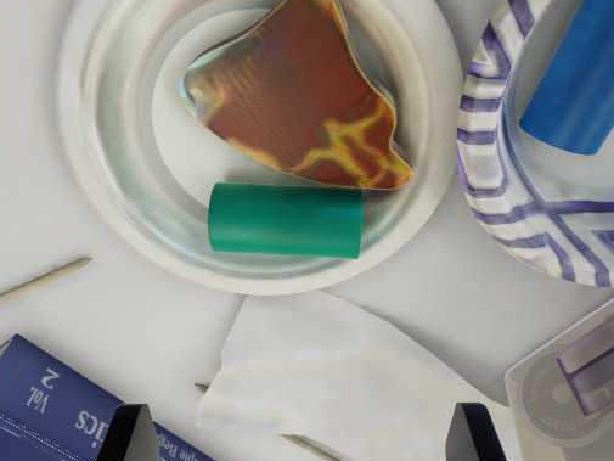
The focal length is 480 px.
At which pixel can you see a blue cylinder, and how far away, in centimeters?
(570,116), 16.3 centimeters

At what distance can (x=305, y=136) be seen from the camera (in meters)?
0.18

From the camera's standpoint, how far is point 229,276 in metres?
0.22

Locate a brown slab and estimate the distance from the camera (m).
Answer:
(308,108), 0.174 m

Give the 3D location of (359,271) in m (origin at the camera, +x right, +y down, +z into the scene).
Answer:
(0.023, 0.019, 0.216)

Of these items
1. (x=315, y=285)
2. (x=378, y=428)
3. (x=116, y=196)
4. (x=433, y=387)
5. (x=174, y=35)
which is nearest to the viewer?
(x=174, y=35)

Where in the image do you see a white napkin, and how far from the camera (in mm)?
[360,403], 281 mm

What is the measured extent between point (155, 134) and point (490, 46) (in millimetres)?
128

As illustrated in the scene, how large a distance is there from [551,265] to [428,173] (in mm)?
59

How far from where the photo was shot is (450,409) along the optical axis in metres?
0.28

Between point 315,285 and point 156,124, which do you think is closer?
point 156,124

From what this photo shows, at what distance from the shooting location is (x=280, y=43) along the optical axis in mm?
162

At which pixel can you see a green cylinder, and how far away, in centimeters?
(319, 209), 18.5 centimeters

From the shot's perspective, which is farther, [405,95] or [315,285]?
[315,285]

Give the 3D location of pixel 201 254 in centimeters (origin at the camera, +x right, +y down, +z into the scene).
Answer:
(-4.8, 1.1, 21.6)

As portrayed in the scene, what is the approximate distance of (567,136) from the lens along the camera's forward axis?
0.17 meters

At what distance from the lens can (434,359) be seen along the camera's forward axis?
25.3 cm

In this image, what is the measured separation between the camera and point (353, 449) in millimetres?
298

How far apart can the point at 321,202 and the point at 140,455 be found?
0.356 feet

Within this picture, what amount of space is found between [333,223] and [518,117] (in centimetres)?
8.3

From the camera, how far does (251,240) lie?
188 mm
